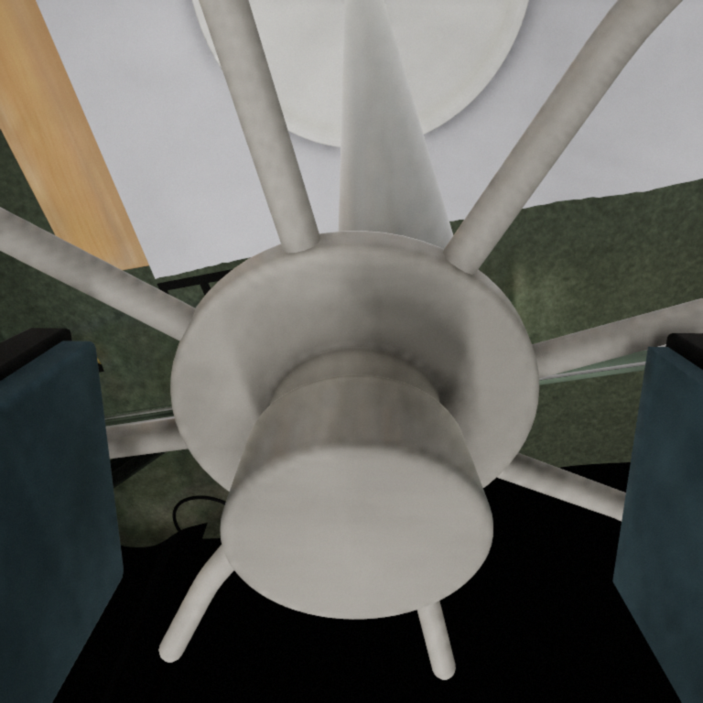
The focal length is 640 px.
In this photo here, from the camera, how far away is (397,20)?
1.332 feet

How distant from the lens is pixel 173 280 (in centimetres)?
126.9

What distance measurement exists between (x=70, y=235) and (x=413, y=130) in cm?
47.3

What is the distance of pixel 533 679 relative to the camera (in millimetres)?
1152

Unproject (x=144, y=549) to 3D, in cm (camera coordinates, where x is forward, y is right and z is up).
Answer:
(173.6, -56.1, -53.6)

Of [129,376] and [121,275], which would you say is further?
[129,376]

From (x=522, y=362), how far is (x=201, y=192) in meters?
0.456

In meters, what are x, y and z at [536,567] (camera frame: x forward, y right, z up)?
(1.333, 0.385, -0.450)

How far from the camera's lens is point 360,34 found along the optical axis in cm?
20.5

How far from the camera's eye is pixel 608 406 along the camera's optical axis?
145.4 cm

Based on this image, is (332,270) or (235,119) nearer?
(332,270)

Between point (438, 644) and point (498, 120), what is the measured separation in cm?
41.8

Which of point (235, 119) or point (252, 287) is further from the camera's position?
point (235, 119)

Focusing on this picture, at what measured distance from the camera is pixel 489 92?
442mm

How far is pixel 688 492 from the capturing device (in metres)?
0.056

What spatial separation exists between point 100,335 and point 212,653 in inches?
29.25

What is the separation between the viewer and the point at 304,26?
0.409 meters
